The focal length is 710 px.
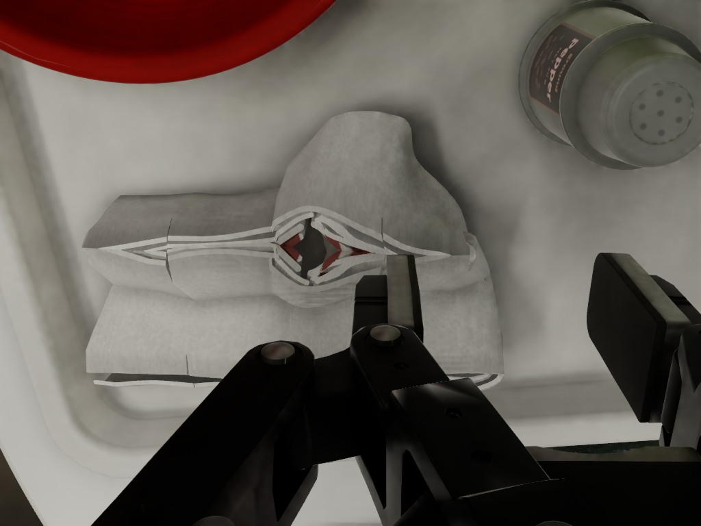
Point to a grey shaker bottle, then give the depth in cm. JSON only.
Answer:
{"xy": [591, 101], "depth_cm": 18.5}

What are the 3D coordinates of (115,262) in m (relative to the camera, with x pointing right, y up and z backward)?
(-0.079, 0.000, -0.240)

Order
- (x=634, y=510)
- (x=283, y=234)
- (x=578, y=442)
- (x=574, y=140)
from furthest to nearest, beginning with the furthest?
(x=578, y=442) > (x=283, y=234) > (x=574, y=140) > (x=634, y=510)

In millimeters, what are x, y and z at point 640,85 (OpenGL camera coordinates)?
(71, 43, -175)

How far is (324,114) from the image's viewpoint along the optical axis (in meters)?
0.25

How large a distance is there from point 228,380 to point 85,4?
0.15 m

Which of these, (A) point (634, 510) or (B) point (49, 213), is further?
(B) point (49, 213)

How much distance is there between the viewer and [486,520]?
74 millimetres

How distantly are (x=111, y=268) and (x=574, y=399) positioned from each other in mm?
178

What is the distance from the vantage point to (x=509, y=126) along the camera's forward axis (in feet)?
0.81

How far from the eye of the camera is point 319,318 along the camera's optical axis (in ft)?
0.81

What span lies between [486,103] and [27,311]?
0.18 m

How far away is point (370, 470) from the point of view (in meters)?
0.12

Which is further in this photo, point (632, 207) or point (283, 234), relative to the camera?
point (632, 207)

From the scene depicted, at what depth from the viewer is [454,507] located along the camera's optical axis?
81mm

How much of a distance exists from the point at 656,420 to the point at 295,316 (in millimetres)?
134

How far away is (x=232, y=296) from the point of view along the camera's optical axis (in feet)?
0.84

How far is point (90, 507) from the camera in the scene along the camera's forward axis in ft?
1.08
